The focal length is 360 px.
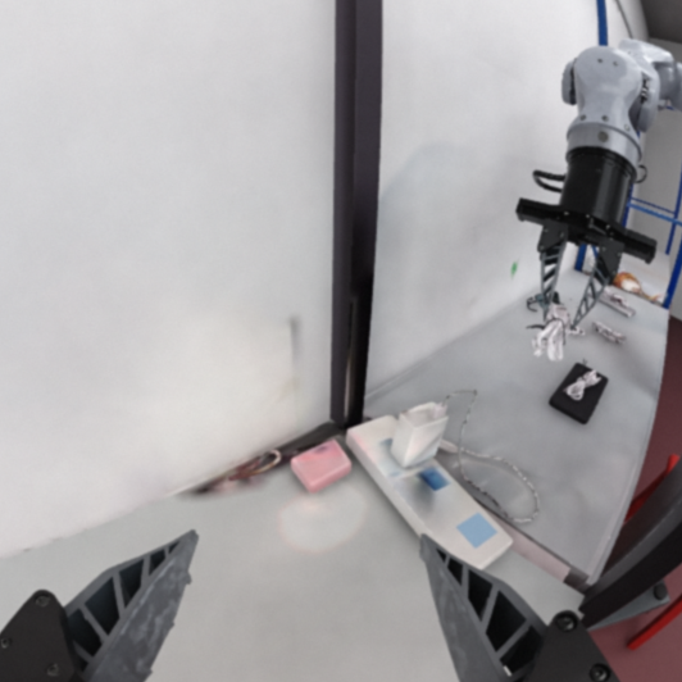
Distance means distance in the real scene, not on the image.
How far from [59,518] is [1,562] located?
104mm

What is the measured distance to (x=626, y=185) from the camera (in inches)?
9.09

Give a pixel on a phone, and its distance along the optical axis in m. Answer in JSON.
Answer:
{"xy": [586, 404], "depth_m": 0.467}

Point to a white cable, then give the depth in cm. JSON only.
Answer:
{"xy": [454, 449], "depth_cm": 41.3}

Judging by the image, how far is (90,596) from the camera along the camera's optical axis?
64mm

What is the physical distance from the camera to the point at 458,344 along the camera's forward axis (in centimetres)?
63.7

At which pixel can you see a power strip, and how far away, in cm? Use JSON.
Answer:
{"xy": [465, 527], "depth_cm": 29.7}

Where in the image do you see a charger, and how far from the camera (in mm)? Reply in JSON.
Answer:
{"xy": [408, 446], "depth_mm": 347}

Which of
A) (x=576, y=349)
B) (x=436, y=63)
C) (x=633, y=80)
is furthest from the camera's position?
(x=576, y=349)

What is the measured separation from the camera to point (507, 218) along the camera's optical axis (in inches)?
23.64

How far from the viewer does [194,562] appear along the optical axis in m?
0.28

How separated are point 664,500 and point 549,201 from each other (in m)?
0.69

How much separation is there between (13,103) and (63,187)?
7.5cm

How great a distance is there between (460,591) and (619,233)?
0.31 meters

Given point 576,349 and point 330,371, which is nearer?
point 330,371

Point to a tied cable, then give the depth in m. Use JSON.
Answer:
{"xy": [564, 322], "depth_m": 0.265}

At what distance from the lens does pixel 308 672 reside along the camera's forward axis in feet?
0.66

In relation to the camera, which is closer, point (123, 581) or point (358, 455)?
point (123, 581)

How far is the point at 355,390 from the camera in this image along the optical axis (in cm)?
43.3

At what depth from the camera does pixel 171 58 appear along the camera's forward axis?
180 millimetres

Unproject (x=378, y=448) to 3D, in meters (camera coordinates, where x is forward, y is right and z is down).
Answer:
(0.387, 0.042, 0.119)

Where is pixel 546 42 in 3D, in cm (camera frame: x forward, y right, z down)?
(48.2, 44.1, -61.3)
